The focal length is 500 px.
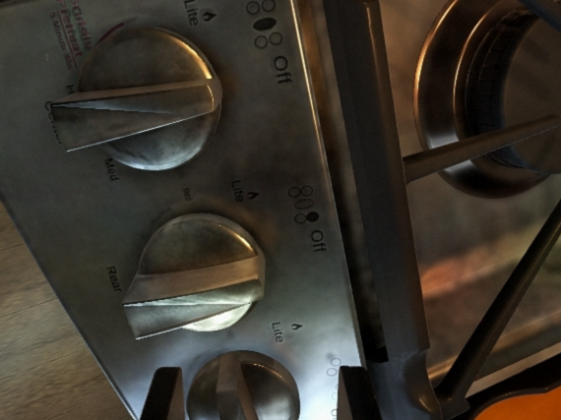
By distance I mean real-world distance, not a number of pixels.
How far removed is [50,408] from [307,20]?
123.4 centimetres

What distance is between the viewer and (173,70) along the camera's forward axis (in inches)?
6.81

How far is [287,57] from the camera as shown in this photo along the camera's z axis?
18.5 cm

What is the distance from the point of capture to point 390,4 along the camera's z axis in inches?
10.44

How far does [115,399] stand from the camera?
1.219m

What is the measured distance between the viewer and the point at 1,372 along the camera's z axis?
1.109m

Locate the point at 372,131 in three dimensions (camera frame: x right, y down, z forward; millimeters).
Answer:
(36, -30, 196)

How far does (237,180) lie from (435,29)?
6.03 inches

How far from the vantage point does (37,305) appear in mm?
1098

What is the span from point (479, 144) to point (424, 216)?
9.8 centimetres

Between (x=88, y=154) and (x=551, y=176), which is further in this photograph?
(x=551, y=176)

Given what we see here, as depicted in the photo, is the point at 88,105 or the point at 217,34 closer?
the point at 88,105

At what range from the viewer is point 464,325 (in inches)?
11.85

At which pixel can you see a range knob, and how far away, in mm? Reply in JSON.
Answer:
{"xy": [173, 276], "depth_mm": 195}

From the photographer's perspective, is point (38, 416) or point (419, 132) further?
point (38, 416)

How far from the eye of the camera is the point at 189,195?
20.4 centimetres

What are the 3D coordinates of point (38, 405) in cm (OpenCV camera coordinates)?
(-56.0, 45.4, 115.8)

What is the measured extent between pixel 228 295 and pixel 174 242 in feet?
0.104
